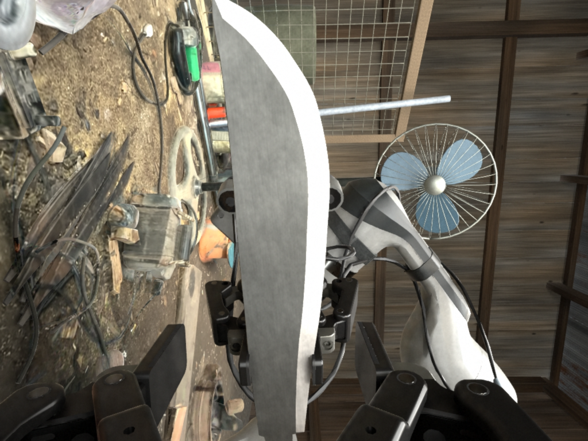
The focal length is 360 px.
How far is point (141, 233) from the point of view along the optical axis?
2.637ft

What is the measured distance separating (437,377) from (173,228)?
2.016ft

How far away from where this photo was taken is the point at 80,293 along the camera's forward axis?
0.665 meters

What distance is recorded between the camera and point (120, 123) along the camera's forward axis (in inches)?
32.99

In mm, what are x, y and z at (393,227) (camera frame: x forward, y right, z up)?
(461, 128, -9)

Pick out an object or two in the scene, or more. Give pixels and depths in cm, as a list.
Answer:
- grey machete blade [277, 302]: 23.2 cm
- pale wood offcut [112, 265]: 75.4 cm
- grey electric motor [158, 240]: 80.1 cm
- dark blade blank [86, 228]: 66.5 cm

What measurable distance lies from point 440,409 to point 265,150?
0.517 ft

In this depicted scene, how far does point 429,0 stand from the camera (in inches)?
55.03

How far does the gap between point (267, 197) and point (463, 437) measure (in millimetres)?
154

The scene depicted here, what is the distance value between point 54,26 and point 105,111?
0.370 m

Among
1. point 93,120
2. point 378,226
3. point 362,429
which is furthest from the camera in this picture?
point 93,120

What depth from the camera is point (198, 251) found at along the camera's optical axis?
148.9cm

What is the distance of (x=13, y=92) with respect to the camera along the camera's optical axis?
453mm

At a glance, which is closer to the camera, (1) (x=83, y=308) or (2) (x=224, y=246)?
(1) (x=83, y=308)

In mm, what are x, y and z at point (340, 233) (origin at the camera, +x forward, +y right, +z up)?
(468, 61, -18)

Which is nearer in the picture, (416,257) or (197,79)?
(416,257)

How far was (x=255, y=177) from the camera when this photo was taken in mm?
215

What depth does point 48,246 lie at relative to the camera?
528mm
